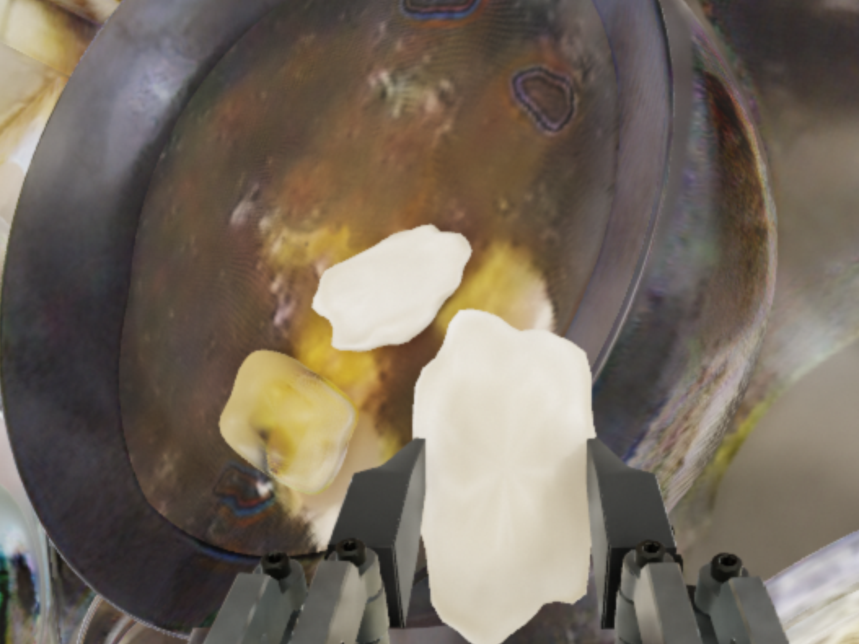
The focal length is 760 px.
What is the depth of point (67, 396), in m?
0.372
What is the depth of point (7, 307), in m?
0.376
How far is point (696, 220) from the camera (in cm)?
28.9
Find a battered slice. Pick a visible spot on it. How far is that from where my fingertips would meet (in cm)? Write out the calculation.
Where the fingertips would meet: at (506, 440), depth: about 19.1 cm
Battered slice: at (537, 396), depth: about 18.0 cm
Forward = object depth - fingertip depth = 18.0 - 19.1 = -1.1 cm
Right of the fingertips: about 0.7 cm
Down from the fingertips: about -1.2 cm
Distance = sqrt(forward^2 + right^2 + down^2) = sqrt((-1.1)^2 + 0.7^2 + (-1.2)^2) = 1.8 cm
